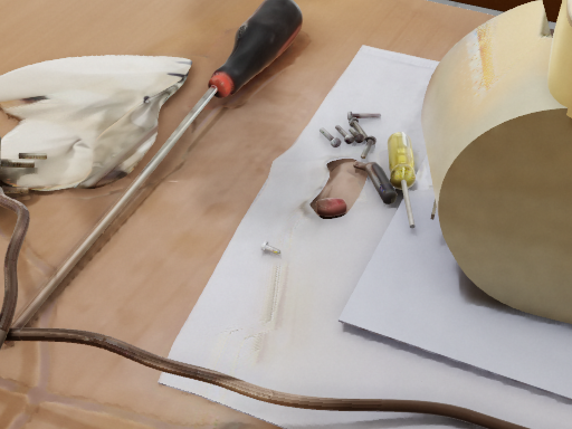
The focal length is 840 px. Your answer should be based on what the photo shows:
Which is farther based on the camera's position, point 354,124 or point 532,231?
point 354,124

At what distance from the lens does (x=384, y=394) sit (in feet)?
1.327

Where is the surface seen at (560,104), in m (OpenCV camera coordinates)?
(0.115, -0.046, 0.356)

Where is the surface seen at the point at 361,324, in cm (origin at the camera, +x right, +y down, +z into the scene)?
(3.9, 5.6, 43.0)

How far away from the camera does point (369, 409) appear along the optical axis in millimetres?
383

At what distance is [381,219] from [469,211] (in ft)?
0.337

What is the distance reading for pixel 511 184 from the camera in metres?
0.386

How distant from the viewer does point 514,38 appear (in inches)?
15.85

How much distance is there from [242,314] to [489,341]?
0.418 feet

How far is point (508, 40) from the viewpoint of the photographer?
40.4cm

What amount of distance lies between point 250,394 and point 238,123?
0.251m

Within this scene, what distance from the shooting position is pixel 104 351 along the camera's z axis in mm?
427

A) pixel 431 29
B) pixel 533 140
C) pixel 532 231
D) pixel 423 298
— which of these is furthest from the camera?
pixel 431 29

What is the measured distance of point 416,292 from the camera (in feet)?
1.468

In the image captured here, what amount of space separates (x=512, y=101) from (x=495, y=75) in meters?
0.026

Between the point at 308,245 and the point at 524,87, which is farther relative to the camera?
the point at 308,245

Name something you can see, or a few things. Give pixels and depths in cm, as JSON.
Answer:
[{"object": "small reddish block", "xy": [336, 209], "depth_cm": 50.0}, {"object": "long screwdriver", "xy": [273, 20], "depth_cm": 62.0}, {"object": "small yellow handled screwdriver", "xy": [397, 161], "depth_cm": 51.6}]

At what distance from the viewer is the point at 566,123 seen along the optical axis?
0.358m
